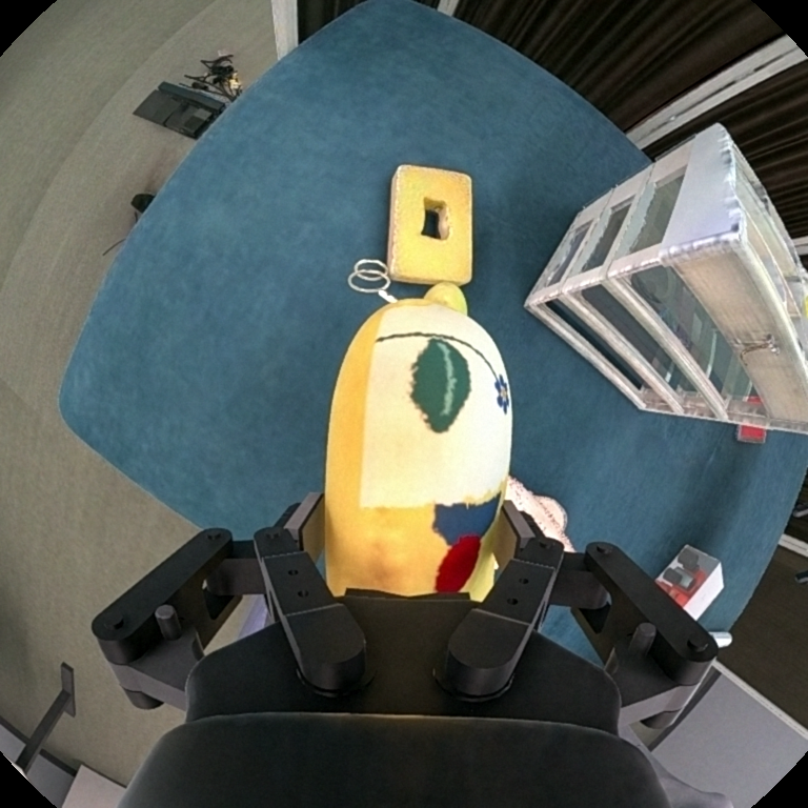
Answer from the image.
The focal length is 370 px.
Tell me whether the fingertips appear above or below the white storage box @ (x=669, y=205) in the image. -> Below.
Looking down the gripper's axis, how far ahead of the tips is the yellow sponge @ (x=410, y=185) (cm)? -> 16.7 centimetres.
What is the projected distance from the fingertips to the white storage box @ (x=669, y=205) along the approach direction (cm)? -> 7.6 centimetres.
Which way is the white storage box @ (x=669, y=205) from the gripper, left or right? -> Right.
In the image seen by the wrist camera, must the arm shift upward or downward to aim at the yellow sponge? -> Up.
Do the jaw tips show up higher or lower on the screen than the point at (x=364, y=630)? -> Higher.
